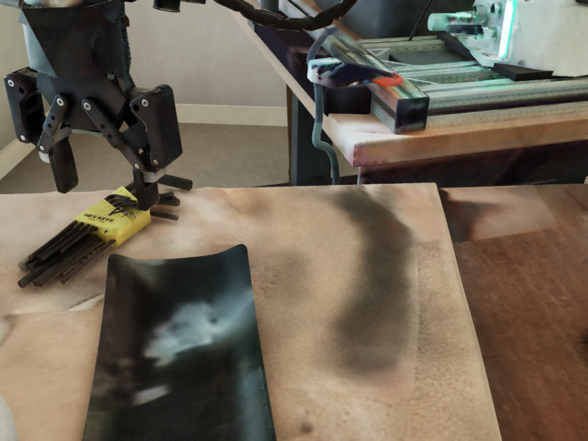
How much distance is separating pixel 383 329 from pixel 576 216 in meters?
0.274

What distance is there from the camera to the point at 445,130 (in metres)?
0.681

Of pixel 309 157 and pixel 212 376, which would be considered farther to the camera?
pixel 309 157

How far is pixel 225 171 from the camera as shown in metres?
2.354

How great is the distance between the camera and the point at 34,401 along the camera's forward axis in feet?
1.189

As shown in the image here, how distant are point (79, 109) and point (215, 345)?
0.705 feet

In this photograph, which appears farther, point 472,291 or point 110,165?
point 110,165

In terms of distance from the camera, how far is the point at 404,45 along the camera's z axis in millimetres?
843

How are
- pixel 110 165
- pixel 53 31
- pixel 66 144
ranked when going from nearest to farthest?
1. pixel 53 31
2. pixel 66 144
3. pixel 110 165

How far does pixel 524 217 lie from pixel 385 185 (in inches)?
5.49

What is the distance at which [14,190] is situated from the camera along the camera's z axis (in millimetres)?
2204

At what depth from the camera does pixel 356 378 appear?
381 millimetres

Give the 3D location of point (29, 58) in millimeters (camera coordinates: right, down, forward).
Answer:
(-194, -119, 434)

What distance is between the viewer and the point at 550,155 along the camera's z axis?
0.743 meters

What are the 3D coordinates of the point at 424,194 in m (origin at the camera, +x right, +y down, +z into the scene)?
(0.132, -0.026, 0.598)

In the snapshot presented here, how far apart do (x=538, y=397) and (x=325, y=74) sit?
1.383ft

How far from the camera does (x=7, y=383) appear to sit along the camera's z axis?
14.77 inches
